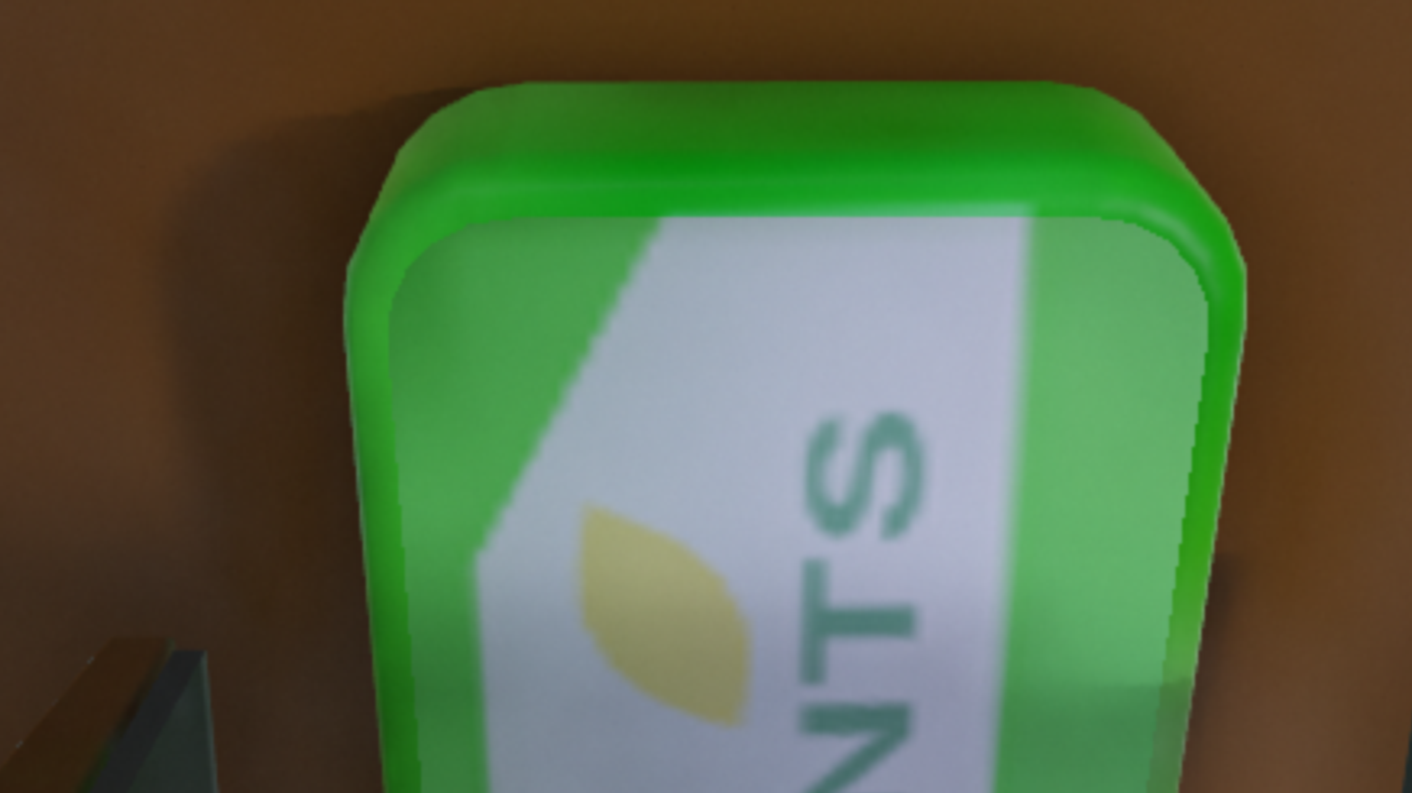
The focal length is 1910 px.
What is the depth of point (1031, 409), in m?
0.11
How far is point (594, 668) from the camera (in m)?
0.12
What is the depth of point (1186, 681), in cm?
12.0
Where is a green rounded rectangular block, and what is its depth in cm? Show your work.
Position in the image: (876, 771)
Opposite edges: (369, 636), (1201, 636)
Size in the image = 1201 - 369 = 832 px
Real size ≈ 5.1 cm
Depth = focal length · real size / size in the image = 1910 · 5.1 / 832 = 11.7 cm
